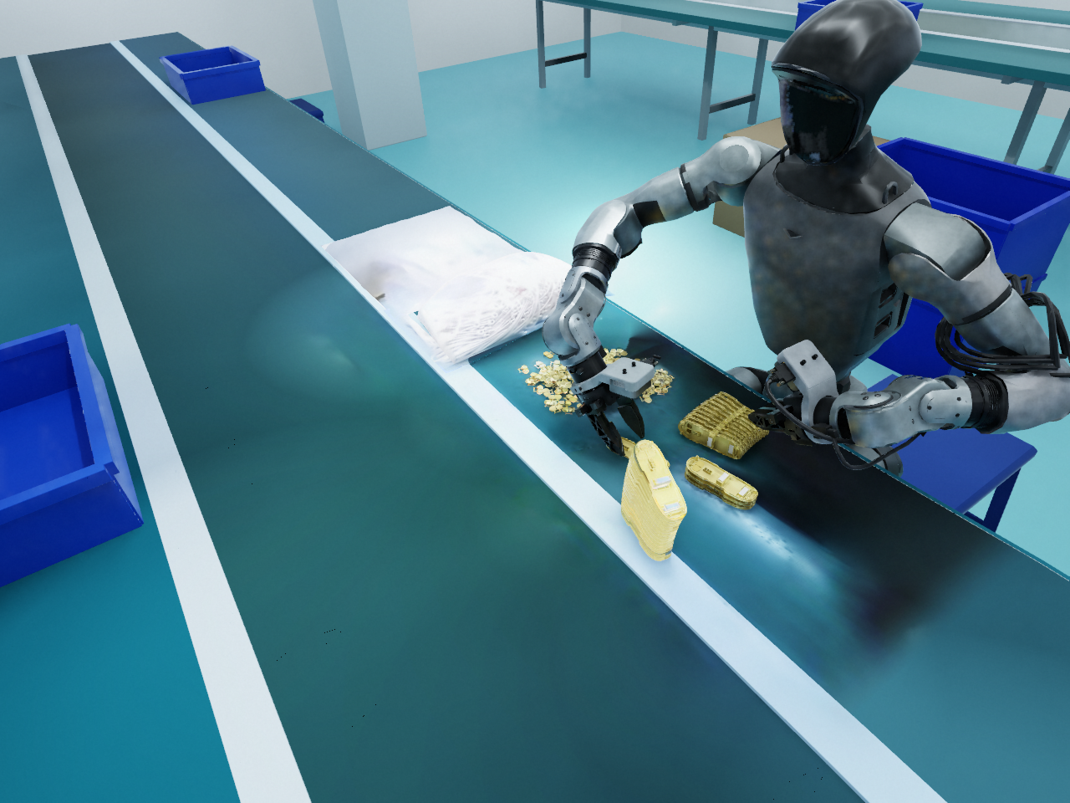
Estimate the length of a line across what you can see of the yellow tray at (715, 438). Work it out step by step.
Real size ≈ 9.9 cm
Opposite edges: (677, 424), (742, 453)
Size in pixels = √((742 - 677)² + (453 - 424)²) = 71 px
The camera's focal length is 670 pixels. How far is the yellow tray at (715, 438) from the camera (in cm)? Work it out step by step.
Distance from the camera = focal length × real size / size in pixels = 670 × 9.9 / 71 = 93.4 cm
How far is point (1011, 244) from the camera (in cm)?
185.0
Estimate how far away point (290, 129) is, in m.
2.234
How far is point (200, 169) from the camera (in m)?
1.977
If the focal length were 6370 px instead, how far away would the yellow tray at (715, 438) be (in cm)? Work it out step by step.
Distance from the camera = focal length × real size / size in pixels = 6370 × 9.9 / 71 = 888.2 cm
